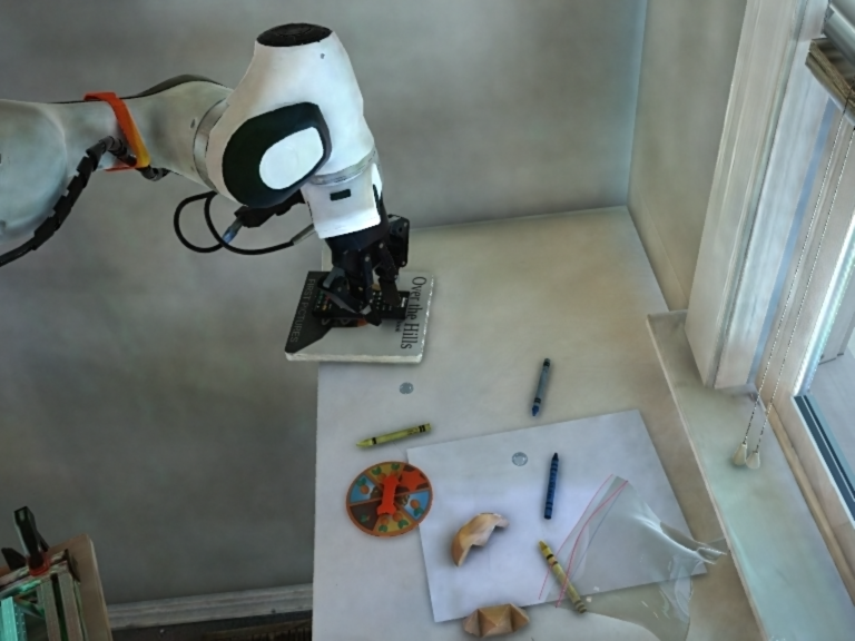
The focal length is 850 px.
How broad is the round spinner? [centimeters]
9.8 centimeters
